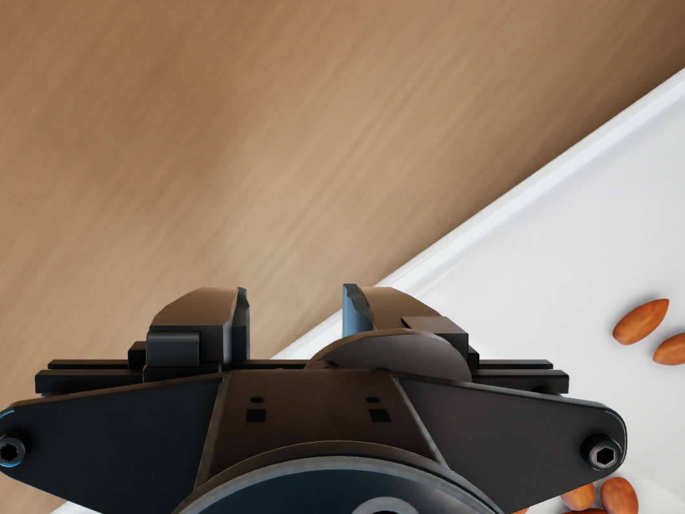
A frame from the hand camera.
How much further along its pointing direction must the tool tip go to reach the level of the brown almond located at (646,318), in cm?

6.3 cm

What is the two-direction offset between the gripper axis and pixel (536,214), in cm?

9.1 cm to the right and 2.5 cm up

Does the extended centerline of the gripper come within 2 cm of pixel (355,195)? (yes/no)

no

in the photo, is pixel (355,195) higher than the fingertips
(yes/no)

yes

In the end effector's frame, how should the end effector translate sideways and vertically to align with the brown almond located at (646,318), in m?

0.130 m to the right and 0.013 m down

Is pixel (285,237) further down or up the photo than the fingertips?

up

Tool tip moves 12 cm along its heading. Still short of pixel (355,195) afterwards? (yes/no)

no

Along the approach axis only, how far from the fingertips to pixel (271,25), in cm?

6.9 cm

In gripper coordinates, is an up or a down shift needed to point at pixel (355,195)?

up

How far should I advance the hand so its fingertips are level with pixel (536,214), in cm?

7.0 cm

